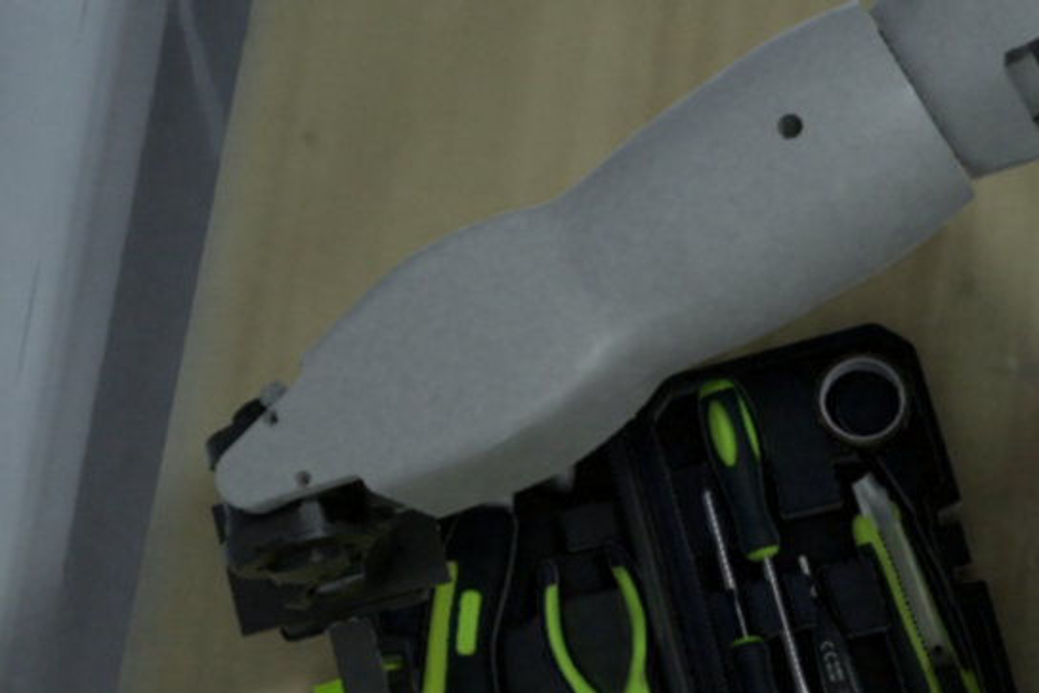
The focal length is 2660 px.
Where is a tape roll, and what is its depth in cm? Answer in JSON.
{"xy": [854, 361], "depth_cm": 138.1}
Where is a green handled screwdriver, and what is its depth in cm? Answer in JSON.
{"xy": [763, 543], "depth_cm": 136.2}
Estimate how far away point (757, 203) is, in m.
1.068
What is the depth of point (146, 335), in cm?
170.7
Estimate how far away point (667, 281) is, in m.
1.080
